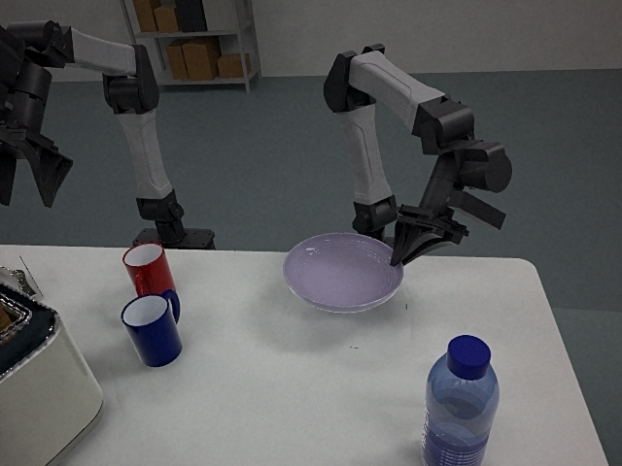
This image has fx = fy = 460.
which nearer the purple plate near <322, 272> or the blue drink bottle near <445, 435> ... blue drink bottle
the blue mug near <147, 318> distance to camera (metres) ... 0.746
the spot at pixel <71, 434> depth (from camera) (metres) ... 0.603
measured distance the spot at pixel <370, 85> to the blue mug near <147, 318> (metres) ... 0.548
